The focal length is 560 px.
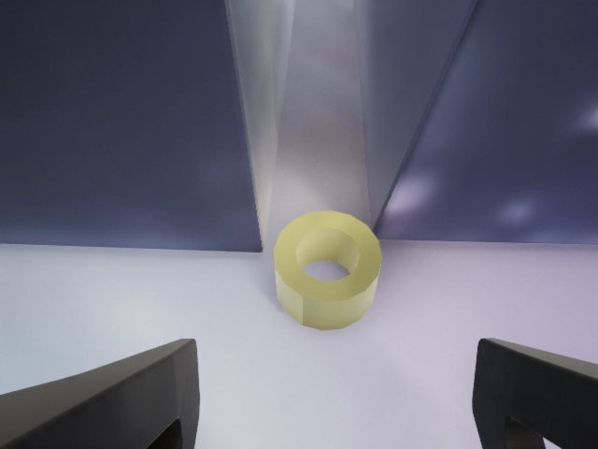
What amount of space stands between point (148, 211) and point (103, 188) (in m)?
0.01

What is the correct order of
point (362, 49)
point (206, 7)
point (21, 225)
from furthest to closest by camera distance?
1. point (362, 49)
2. point (21, 225)
3. point (206, 7)

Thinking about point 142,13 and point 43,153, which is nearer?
point 142,13

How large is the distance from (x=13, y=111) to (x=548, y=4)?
9.2 centimetres

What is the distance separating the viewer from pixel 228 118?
0.328 ft

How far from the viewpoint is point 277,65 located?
148 millimetres

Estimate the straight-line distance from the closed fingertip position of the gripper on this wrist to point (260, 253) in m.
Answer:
0.05

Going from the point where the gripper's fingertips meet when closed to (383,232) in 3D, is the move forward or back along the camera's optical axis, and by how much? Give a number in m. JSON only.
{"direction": "forward", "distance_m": 0.038}

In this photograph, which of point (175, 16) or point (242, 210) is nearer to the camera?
point (175, 16)

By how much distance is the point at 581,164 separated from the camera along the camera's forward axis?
116mm

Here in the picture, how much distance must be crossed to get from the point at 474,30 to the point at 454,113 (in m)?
0.02

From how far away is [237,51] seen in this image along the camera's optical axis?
0.301 ft

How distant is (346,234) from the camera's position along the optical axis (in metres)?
0.13

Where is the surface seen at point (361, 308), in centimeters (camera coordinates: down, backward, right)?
(1.9, -12.4, 1.4)

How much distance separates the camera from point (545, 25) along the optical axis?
3.50 inches

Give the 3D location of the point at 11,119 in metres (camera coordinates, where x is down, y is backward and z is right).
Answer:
(-0.019, -0.102, -0.052)

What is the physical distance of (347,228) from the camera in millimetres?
127

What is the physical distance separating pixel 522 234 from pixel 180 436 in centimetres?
9.2

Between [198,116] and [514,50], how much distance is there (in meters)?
0.06

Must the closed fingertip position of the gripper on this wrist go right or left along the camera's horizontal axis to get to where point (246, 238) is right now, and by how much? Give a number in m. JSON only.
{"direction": "left", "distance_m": 0.019}

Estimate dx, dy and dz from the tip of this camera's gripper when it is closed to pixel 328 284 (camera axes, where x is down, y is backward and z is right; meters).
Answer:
(-0.013, -0.022, 0.000)

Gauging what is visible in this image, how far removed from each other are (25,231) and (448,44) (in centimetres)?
10.2

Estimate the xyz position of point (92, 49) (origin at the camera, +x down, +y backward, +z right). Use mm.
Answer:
(-28, -89, -33)

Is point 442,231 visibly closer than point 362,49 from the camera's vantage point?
Yes

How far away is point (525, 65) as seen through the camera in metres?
0.10

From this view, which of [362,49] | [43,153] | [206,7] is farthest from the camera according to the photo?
[362,49]

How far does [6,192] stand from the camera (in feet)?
0.39
